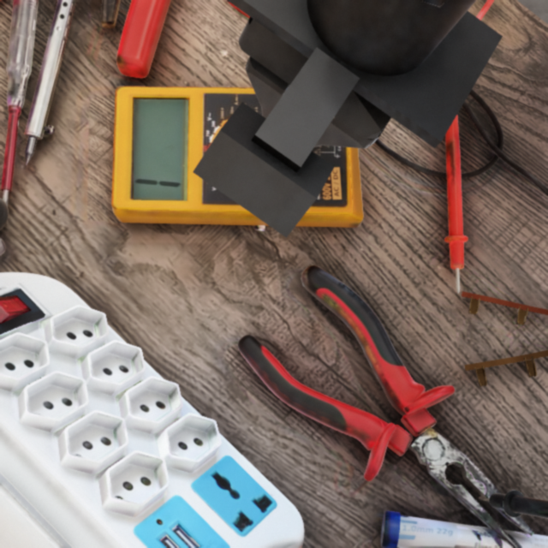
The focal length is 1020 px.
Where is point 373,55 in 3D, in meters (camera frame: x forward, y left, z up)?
(0.392, -0.039, 0.085)

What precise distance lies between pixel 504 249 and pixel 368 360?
0.096 m

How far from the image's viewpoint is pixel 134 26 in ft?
1.793

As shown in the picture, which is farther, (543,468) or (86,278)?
(86,278)

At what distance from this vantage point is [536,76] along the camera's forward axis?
0.554 meters

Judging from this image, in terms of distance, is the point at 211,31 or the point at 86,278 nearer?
the point at 86,278

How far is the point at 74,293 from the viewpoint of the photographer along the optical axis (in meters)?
0.509

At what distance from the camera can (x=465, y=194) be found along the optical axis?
53.7 centimetres

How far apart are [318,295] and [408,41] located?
0.163 m

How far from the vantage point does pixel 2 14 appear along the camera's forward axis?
22.61 inches

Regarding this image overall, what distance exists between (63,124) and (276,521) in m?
0.244

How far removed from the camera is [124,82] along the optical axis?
1.839 feet

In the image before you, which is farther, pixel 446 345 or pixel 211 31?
pixel 211 31

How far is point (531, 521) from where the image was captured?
49.1 centimetres

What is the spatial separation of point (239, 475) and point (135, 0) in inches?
10.29

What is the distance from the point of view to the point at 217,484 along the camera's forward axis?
461 millimetres

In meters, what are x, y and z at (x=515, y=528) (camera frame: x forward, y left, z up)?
(0.491, -0.116, -0.123)
